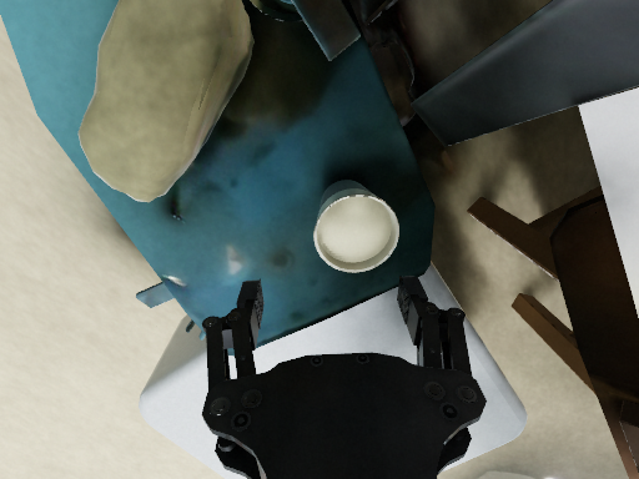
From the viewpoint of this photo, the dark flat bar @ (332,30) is 22 cm away.
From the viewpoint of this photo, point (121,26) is 18 cm away.
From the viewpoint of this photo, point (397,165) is 30 cm away.
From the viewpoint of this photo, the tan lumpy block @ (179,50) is 19 cm away.
